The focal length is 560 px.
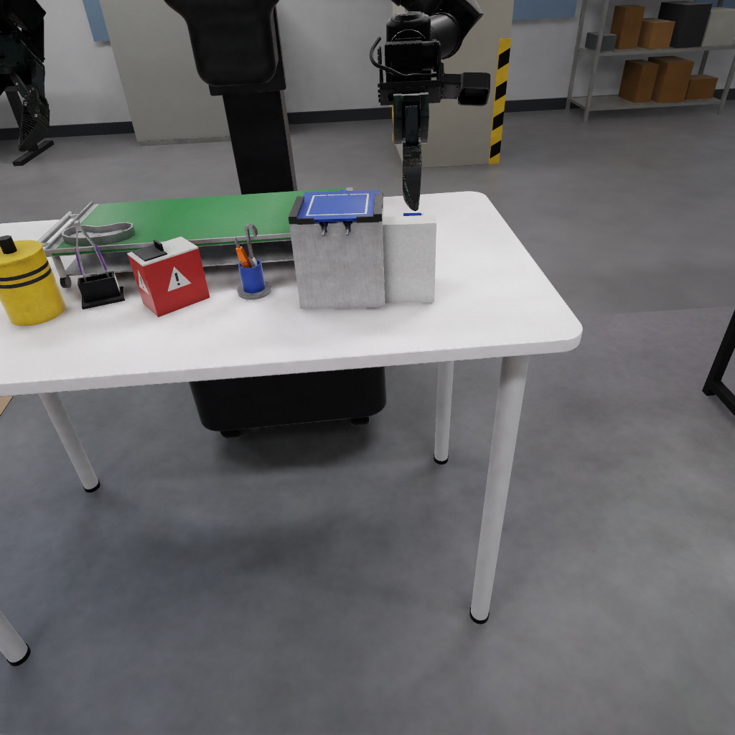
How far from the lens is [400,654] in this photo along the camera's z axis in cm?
122.8

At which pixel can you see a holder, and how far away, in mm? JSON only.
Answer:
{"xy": [103, 285], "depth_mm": 908}

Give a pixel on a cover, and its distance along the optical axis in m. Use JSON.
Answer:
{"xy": [13, 251], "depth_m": 0.837}

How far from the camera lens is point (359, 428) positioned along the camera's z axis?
182.4cm

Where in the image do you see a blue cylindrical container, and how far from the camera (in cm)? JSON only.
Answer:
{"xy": [254, 286], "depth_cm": 90.3}

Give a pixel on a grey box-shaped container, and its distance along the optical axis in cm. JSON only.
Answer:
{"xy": [324, 264], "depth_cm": 82.6}

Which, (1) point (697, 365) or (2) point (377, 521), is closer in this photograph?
(2) point (377, 521)

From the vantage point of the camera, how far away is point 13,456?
5.833 ft

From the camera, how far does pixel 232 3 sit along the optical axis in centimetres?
116.4

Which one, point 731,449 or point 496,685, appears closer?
point 496,685

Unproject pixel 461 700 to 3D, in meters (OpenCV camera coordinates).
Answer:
(0.192, 0.685, 1.146)

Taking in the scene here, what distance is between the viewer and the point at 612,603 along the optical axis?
130.4 cm

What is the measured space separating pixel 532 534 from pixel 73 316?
46.86 inches

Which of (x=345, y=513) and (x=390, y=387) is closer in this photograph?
(x=345, y=513)

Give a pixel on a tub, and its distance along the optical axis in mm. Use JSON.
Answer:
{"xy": [34, 289], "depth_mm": 847}

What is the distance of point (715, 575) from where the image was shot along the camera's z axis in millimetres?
1351

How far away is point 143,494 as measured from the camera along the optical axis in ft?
5.342

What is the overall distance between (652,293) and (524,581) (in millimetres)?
1630

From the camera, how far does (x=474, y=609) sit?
1261mm

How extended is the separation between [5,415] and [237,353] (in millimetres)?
1597

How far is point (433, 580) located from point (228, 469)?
2.306 ft

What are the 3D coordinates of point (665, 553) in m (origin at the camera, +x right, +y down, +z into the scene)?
(0.749, 0.467, 1.406)
